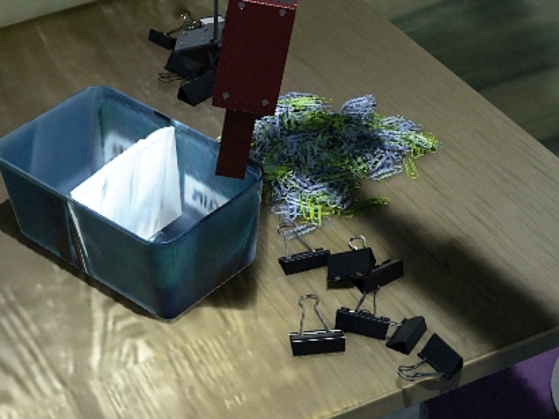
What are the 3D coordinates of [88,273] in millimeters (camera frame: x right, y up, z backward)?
(-161, -54, -1047)

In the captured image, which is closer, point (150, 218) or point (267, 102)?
point (267, 102)

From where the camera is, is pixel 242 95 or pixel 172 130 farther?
pixel 172 130

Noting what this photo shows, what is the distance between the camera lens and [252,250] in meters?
1.047

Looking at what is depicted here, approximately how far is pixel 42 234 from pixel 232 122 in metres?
0.250

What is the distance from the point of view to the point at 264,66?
818 mm

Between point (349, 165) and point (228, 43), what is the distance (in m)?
0.351

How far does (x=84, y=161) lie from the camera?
113.2 cm

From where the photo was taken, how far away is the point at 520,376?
154.3 centimetres

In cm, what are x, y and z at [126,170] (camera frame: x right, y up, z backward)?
(-12.7, 3.2, -103.3)

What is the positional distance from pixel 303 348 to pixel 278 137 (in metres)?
0.262

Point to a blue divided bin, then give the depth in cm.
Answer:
[84,191], 100.0 cm

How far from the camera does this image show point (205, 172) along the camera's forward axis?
1.063 meters

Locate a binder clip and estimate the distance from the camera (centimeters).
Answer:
[409,341], 97.3 centimeters

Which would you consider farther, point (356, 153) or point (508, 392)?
point (508, 392)

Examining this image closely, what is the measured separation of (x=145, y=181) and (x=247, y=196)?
109 millimetres

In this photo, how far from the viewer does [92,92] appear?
110.9 cm

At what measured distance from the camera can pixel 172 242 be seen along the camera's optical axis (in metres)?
0.944

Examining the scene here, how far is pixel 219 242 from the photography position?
998 millimetres
